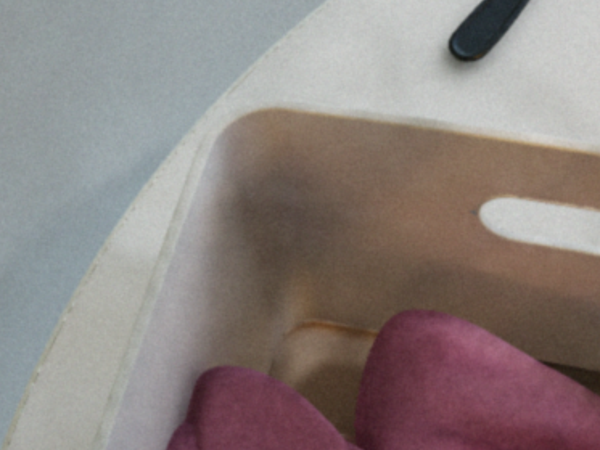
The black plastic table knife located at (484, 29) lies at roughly 34 inches from the camera.
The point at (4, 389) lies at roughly 52 inches from the camera.
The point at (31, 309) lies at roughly 51 inches from the camera.
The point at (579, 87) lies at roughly 33 inches from the camera.
